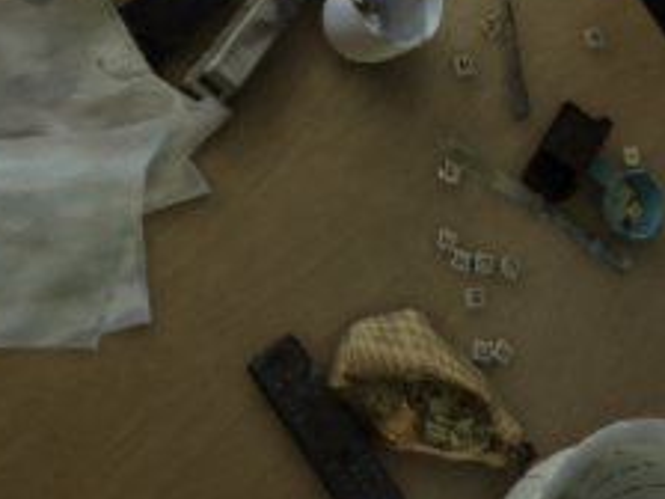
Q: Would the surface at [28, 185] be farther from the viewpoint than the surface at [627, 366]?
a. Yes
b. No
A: b
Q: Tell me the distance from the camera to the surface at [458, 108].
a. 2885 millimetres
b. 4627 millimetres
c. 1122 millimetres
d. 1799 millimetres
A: c
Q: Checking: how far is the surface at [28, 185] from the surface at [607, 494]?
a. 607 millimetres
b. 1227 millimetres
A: a
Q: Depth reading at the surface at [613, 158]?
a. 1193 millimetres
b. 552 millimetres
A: a
